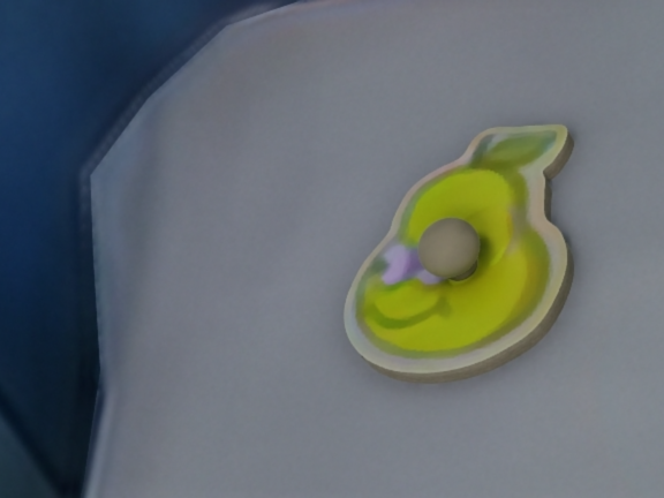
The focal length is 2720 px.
Input: What distance is the surface at (474, 126) from the camera at in inches?
Output: Close to 22.8 in.
Input: What's the depth to the surface at (250, 390) in inches?
Output: Roughly 22.2 in.
Input: Report the depth value at the surface at (24, 413). Report lengths in inches.
Output: Looks like 24.1 in.
Input: Compute the depth of the surface at (178, 100) in camera coordinates. Report lengths in inches.
Output: Its depth is about 24.5 in.
Input: Measure how far the surface at (118, 451) and the surface at (24, 413) are from each other. Report lengths in inches.
Output: Roughly 2.0 in.
Input: Depth to the surface at (213, 360), please. Report lengths in inches.
Output: Estimated at 22.5 in.
Input: Judging from the image, how far is the surface at (178, 100) from the surface at (474, 126) in inches?
Output: Looks like 3.1 in.
